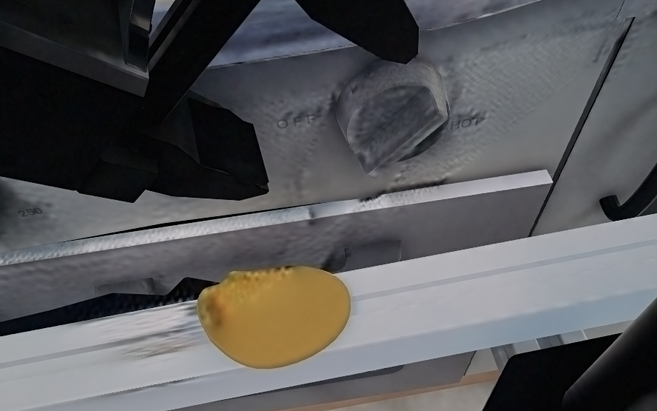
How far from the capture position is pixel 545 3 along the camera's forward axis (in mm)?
164

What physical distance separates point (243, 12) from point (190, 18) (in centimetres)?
1.0

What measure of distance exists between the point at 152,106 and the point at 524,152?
17.1cm

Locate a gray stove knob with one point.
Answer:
(416,104)

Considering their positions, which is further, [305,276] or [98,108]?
[305,276]

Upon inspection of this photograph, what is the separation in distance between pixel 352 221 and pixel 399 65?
0.283 feet

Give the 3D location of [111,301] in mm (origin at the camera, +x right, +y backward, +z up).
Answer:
(-56, -125, -25)

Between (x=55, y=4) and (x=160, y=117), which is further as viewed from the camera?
(x=160, y=117)

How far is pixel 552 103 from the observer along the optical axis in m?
0.202

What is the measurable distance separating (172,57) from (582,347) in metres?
0.101

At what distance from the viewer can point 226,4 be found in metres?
0.100

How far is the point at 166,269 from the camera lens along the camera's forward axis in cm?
24.6

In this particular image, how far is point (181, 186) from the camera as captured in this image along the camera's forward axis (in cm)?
13.1

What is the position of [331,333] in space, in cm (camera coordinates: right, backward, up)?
(0.1, -10.9, -2.9)

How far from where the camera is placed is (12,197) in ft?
0.646

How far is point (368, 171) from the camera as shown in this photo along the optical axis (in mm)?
182

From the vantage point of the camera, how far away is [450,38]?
0.554 ft

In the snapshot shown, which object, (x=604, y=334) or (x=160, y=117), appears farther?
(x=604, y=334)
